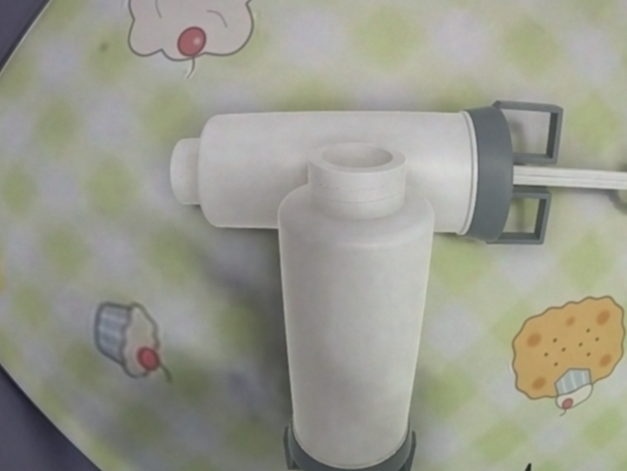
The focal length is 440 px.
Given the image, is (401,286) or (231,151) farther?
(231,151)

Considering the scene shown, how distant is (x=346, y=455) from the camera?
145 mm

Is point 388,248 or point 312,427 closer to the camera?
point 388,248

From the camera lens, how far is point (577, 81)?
16.7 cm

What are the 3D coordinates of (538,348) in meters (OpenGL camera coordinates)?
(0.109, -0.055, -0.191)

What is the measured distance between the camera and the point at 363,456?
0.145 m

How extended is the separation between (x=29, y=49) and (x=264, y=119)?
155mm

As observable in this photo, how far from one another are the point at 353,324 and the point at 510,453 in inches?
6.31

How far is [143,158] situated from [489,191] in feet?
0.496

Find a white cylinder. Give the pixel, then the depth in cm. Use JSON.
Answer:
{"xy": [364, 215], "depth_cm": 11.0}

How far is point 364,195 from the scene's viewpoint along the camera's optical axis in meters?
0.107

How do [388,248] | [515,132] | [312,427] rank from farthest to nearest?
[515,132]
[312,427]
[388,248]

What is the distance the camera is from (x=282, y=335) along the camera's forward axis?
203 mm

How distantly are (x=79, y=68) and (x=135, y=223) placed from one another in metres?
0.085

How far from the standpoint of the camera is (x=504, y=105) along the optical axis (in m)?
0.142

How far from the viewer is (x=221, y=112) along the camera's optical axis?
18.8cm

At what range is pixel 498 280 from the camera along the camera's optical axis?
0.616ft

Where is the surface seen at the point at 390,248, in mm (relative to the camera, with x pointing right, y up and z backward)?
(18, -3, -105)
